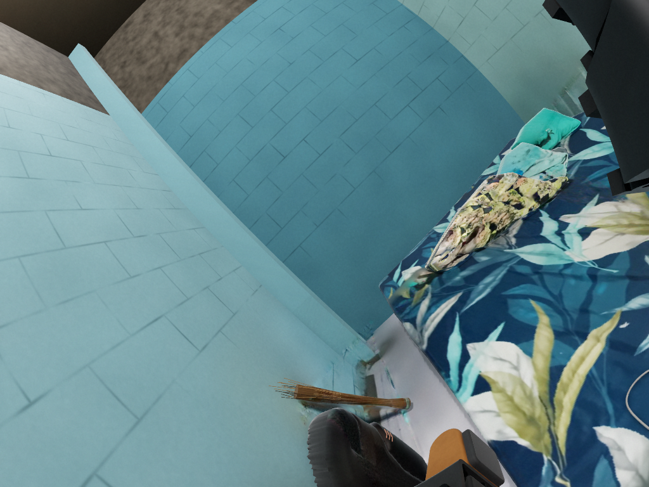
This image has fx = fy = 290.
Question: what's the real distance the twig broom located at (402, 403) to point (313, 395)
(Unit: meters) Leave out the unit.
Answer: 0.392

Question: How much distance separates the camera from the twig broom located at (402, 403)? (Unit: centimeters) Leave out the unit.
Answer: 104.3

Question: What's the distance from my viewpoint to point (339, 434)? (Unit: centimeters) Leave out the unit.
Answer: 60.2

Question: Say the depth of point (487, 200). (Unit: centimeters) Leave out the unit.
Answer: 105.5

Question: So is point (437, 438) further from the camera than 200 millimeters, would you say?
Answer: No.

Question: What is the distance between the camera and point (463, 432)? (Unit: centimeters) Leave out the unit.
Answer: 8.4

